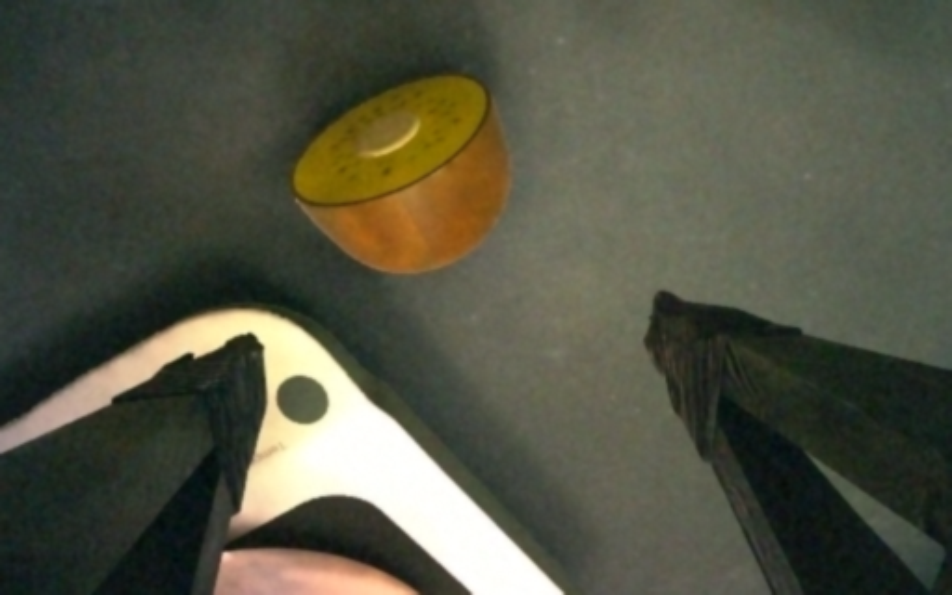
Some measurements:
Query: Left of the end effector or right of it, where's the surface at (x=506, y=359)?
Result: right
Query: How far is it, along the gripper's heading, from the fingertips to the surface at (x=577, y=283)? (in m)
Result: 0.061 meters
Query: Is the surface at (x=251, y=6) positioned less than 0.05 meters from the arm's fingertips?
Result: no
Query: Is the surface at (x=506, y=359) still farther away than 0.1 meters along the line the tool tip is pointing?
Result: no
